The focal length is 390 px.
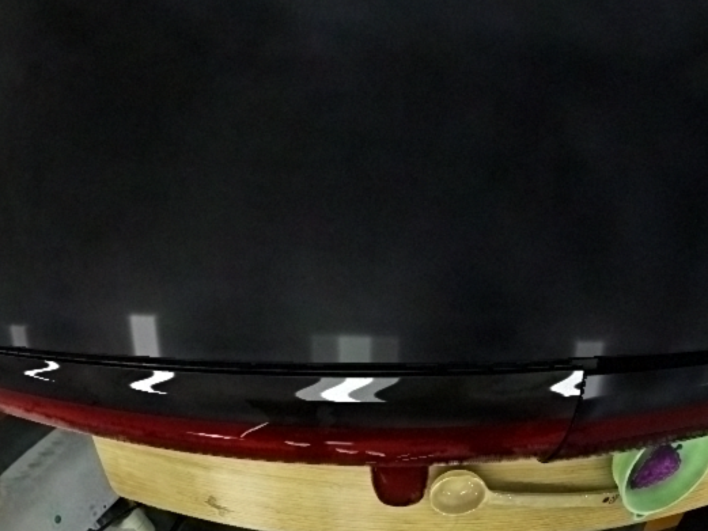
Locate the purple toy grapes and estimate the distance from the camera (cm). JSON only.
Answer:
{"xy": [661, 463], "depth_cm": 31.6}

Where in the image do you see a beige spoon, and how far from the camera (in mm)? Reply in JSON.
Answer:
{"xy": [458, 485], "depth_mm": 384}

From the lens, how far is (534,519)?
0.39 m

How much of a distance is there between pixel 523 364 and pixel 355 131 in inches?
1.80

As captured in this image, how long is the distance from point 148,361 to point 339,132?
5.3 centimetres

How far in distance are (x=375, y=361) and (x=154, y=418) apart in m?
0.05

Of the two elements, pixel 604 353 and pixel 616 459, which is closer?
pixel 604 353

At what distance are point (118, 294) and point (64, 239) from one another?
1.8 cm

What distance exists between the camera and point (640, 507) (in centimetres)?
31.9

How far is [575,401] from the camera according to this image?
5.6 centimetres

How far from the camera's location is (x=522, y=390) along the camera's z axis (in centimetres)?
5.7

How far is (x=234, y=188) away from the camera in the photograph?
0.06 meters

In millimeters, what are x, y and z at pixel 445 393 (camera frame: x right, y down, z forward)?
(14, 20, 58)

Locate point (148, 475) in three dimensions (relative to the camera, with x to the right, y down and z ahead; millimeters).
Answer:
(-299, 283, 439)

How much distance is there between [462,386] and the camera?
58mm

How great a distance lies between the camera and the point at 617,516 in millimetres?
375

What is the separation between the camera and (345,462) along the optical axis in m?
0.07

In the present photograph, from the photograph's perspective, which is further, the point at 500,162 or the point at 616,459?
the point at 616,459
